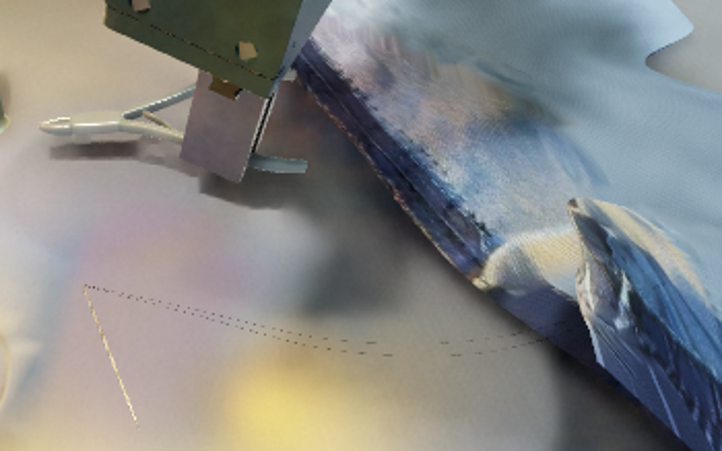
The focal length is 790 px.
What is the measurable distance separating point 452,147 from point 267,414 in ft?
0.51

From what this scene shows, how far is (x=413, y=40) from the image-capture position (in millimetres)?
401

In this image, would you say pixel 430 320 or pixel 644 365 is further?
pixel 430 320

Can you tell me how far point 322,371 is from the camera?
252 millimetres

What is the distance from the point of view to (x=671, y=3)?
554mm

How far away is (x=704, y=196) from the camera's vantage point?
35.7 centimetres

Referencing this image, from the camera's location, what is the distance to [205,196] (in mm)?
310

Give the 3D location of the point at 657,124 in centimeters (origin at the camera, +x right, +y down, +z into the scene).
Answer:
(15.1, -5.1, 39.6)

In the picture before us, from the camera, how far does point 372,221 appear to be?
1.036ft

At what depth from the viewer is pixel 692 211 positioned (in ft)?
1.14

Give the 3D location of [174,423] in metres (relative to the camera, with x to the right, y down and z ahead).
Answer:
(-0.054, 0.058, 0.229)

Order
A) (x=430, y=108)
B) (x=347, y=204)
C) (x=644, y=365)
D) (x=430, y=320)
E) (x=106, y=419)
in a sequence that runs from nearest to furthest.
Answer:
(x=644, y=365)
(x=106, y=419)
(x=430, y=320)
(x=347, y=204)
(x=430, y=108)

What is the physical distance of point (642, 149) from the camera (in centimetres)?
37.7

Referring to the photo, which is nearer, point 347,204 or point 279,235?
point 279,235

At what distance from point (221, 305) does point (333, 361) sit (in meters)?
0.04

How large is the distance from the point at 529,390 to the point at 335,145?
14.7 cm

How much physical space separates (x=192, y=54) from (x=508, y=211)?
0.531ft

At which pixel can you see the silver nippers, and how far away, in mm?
(108,120), 306 mm
